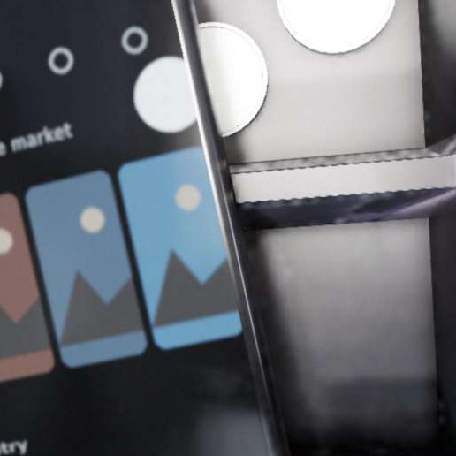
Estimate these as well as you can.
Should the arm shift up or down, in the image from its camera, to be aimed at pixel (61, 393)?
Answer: Down
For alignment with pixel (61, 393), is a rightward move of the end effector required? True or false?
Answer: False
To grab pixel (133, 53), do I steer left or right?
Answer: Left
